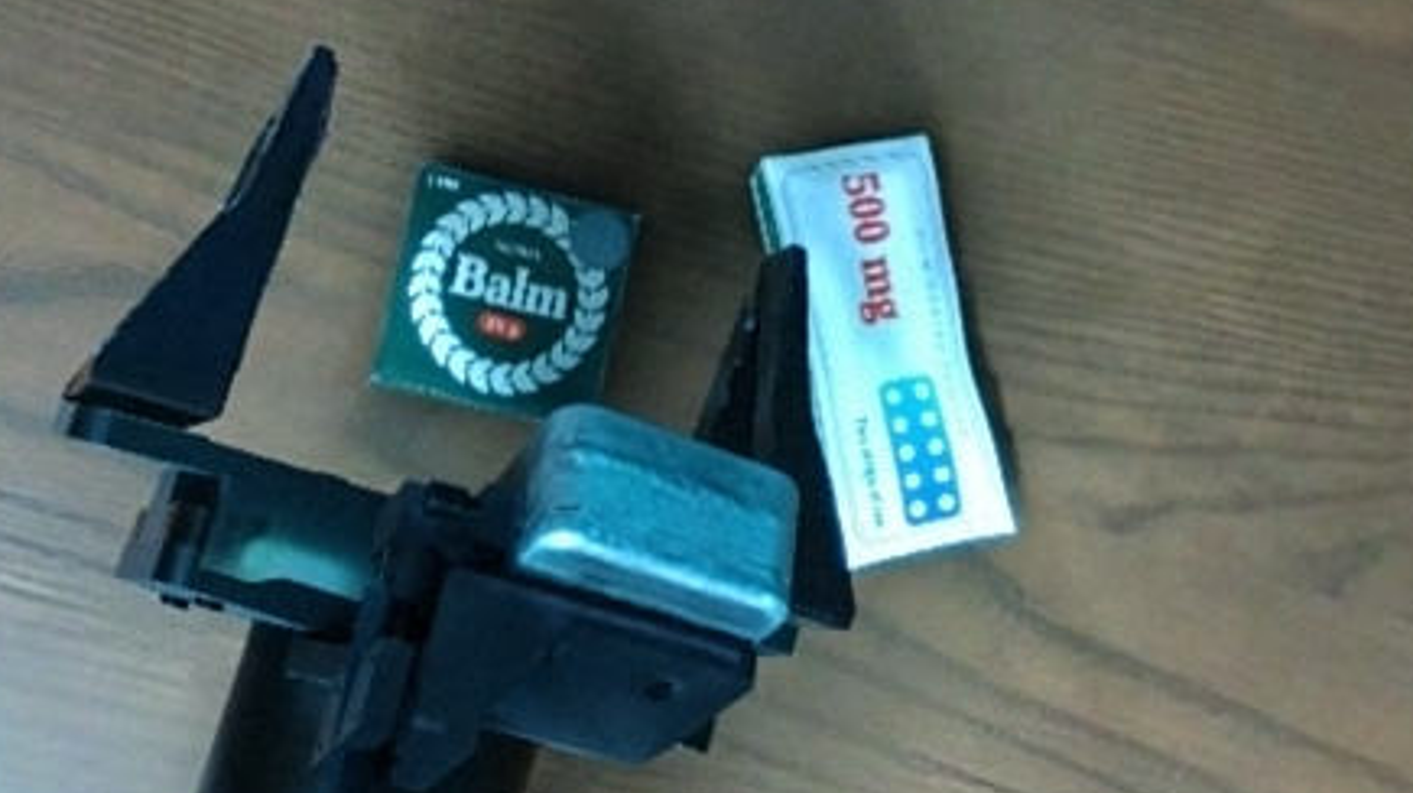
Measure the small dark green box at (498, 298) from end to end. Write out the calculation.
Real span: about 6.3 cm
Edge pixels: (393, 273), (613, 326)
Span in pixels = sqrt((613 - 393)^2 + (326 - 273)^2) = 226 px
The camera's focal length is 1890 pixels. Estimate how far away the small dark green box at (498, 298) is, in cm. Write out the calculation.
Depth = focal length * real span / span in pixels = 1890 * 6.3 / 226 = 52.7 cm
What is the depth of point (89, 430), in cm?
29.7
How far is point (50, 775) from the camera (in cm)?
51.6
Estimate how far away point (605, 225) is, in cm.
53.6
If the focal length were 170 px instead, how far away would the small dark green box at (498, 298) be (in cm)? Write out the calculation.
Depth = focal length * real span / span in pixels = 170 * 6.3 / 226 = 4.7 cm
